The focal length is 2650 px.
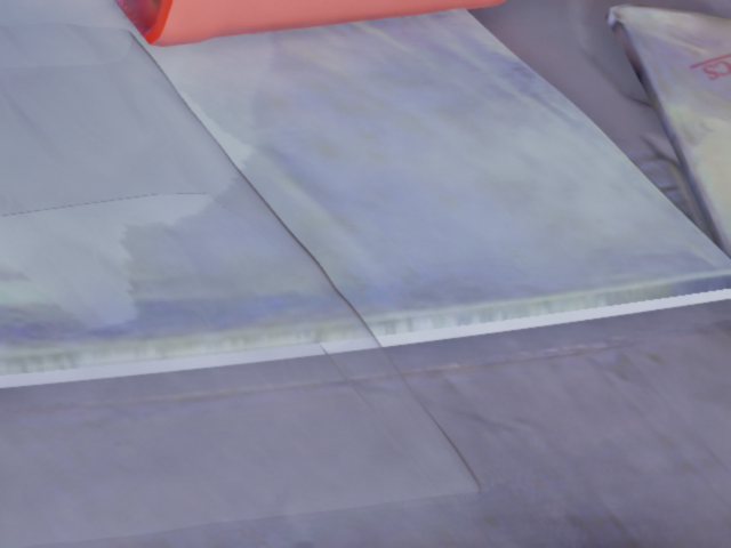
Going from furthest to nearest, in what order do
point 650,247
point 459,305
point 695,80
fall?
point 695,80 → point 650,247 → point 459,305

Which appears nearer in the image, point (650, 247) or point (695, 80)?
point (650, 247)

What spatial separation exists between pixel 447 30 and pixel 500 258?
0.108 metres

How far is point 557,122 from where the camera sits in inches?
26.14

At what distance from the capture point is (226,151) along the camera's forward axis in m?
0.610

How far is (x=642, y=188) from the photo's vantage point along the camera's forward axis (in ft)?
2.132

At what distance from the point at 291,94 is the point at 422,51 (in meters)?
0.051

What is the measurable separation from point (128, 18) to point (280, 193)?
77 mm

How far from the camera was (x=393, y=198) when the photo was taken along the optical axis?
0.613 m

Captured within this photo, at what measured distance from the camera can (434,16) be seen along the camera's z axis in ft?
2.288

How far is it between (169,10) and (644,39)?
152mm

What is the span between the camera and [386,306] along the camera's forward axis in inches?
22.54

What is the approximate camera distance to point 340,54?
0.666 metres

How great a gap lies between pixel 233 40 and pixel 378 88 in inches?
1.49

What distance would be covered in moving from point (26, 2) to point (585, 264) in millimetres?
150

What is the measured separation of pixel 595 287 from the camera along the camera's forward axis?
605mm

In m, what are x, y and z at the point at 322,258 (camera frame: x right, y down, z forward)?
(-0.009, -0.003, 0.582)

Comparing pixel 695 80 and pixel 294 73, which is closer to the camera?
pixel 294 73

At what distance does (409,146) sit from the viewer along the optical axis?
636 mm

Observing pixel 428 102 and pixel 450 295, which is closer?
pixel 450 295

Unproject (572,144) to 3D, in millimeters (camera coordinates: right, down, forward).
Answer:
(51, -32, 657)

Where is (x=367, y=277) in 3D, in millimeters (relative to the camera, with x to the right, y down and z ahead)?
(0, 1, 580)

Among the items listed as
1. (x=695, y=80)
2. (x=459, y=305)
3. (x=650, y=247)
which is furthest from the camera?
(x=695, y=80)
